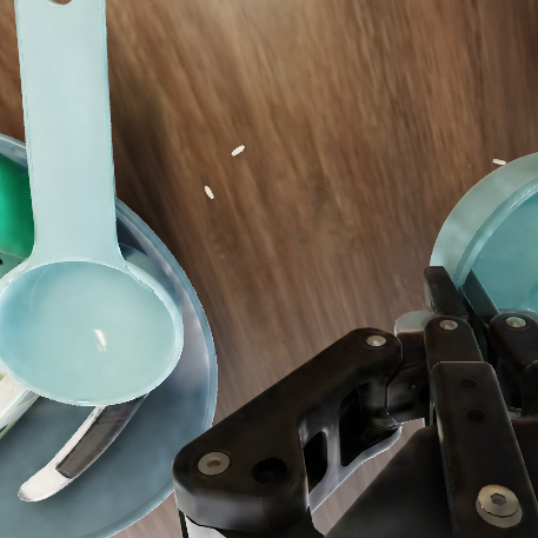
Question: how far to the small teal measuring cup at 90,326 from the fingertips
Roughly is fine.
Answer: About 5 in straight-line.

